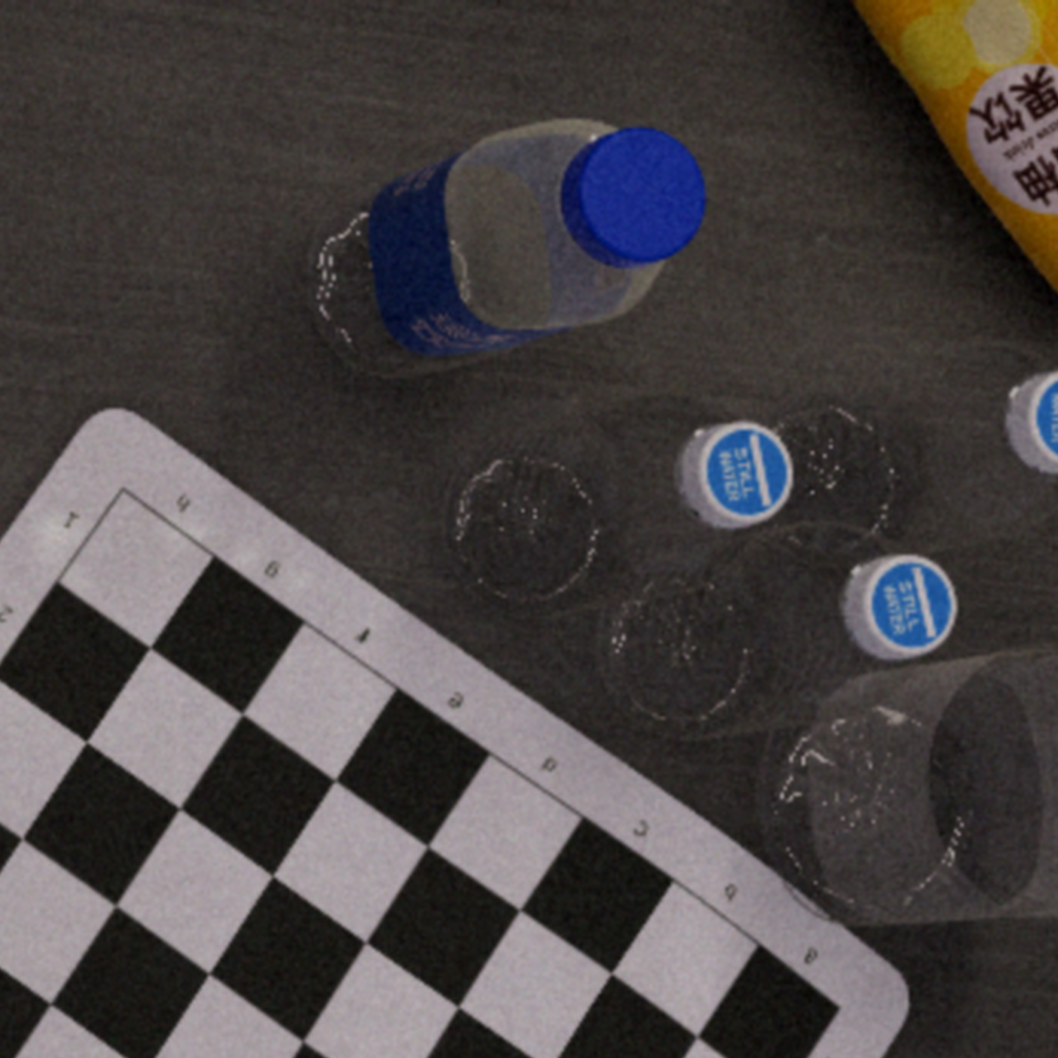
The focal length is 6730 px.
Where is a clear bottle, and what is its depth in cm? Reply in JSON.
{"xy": [571, 529], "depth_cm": 202.7}
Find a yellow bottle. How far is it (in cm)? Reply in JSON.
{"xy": [986, 83], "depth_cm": 216.7}
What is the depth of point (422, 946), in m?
2.129
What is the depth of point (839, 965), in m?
2.181
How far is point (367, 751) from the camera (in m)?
2.127
